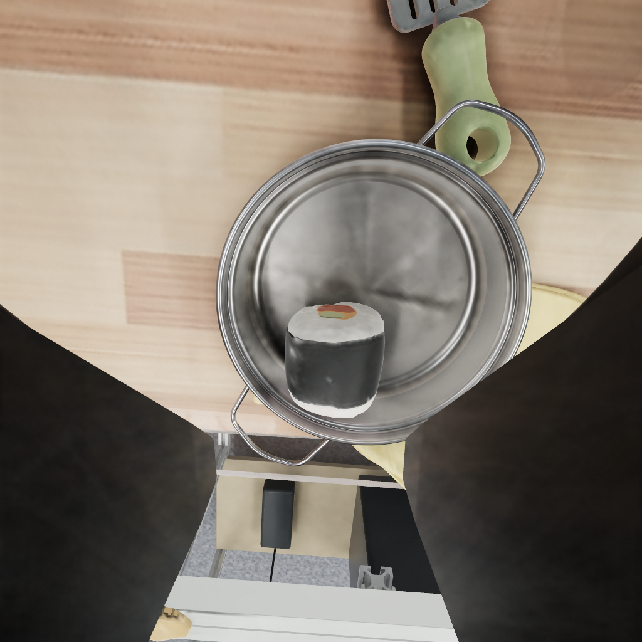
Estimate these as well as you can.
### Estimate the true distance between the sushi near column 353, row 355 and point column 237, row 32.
roughly 114 mm

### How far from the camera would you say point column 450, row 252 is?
roughly 150 mm

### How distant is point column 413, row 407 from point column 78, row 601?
roughly 121 mm

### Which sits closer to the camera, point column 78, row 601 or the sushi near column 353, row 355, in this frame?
point column 78, row 601

